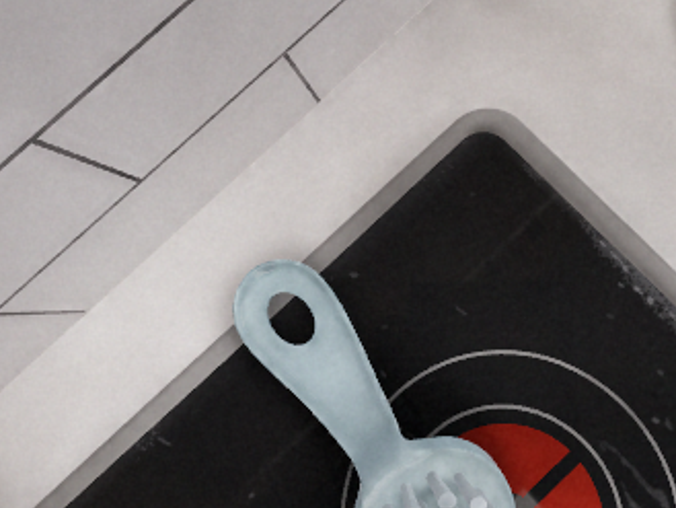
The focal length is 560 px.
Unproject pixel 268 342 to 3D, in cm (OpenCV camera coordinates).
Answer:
(-1.9, 2.5, 17.1)

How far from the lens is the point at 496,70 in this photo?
0.17 m

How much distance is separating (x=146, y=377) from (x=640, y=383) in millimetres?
145

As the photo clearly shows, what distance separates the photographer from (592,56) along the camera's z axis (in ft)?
0.54

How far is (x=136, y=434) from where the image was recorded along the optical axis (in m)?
0.18

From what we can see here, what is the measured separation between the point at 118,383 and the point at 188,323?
0.03 metres

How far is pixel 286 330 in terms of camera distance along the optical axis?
17.3 centimetres

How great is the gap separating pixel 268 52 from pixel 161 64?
0.03m

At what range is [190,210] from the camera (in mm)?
184

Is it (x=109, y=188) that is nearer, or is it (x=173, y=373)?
(x=109, y=188)

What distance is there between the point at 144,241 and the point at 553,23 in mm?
144

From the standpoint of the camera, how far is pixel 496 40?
0.17 metres

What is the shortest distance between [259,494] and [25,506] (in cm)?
7.4

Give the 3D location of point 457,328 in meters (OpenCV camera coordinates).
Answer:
(0.035, 0.021, 0.162)

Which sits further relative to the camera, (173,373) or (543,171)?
(173,373)

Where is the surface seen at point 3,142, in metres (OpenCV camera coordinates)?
(-0.061, -0.021, 0.113)

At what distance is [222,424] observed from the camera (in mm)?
175

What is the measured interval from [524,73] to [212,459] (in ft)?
0.49

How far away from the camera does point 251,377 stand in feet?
0.57

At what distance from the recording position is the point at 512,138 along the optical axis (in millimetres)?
163
